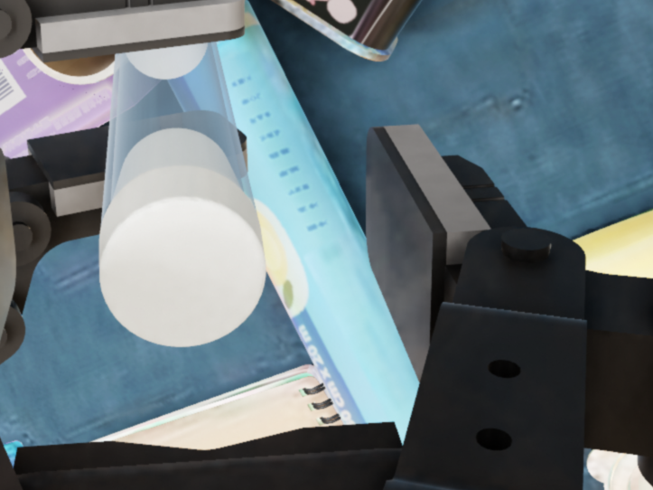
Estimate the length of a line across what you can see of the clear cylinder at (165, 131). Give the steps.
Real size: about 1.9 cm
Opposite edges: (108, 136), (236, 127)
Size in pixels = sqrt((236 - 108)^2 + (136 - 127)^2) = 128 px
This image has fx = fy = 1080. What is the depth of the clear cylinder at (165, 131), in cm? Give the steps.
Distance from the camera = focal length * real size / size in pixels = 1080 * 1.9 / 128 = 16.0 cm
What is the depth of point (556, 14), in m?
0.429
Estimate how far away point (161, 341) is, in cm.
13.1
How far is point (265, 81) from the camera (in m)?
0.435
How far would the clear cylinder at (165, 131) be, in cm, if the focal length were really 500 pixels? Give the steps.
Distance from the camera = focal length * real size / size in pixels = 500 * 1.9 / 128 = 7.4 cm
